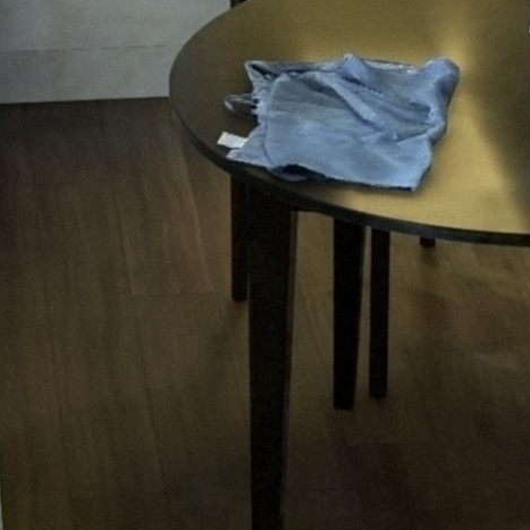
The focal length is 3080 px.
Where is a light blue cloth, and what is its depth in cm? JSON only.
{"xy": [326, 134], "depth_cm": 422.2}
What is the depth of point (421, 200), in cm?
406.1
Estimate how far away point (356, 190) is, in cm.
408.9
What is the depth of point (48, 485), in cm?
489.5
